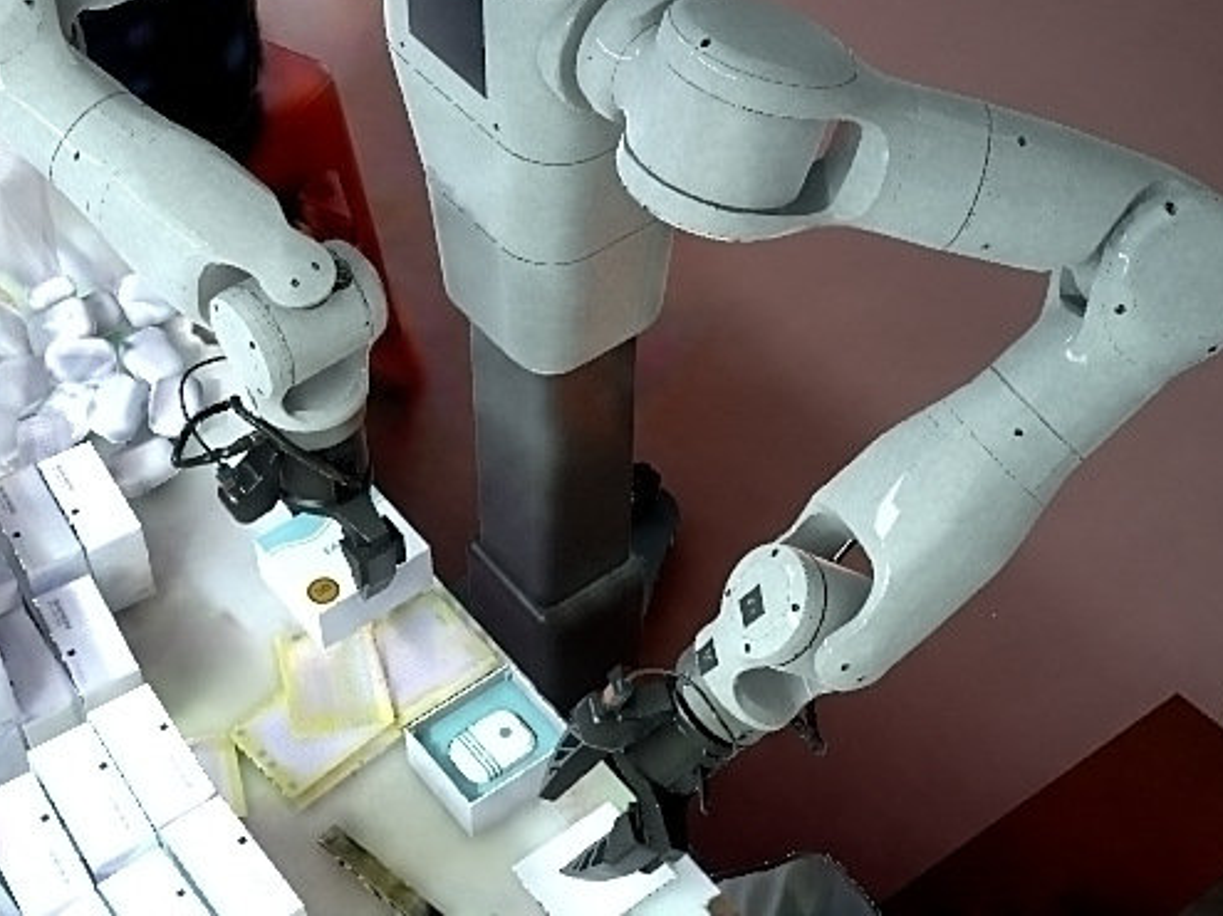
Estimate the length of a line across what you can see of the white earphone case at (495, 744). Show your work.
Actual size ≈ 5.8 cm
Endpoints: (460, 768), (525, 725)
Apparent size = √((525 - 460)² + (768 - 725)²) = 78 px
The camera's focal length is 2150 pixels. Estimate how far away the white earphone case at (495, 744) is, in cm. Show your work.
Depth = focal length × actual size / apparent size = 2150 × 5.8 / 78 = 159.9 cm
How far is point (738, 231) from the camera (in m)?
1.263
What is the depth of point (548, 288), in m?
1.509
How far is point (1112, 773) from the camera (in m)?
1.955
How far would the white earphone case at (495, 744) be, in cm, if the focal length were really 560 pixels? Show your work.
Depth = focal length × actual size / apparent size = 560 × 5.8 / 78 = 41.6 cm
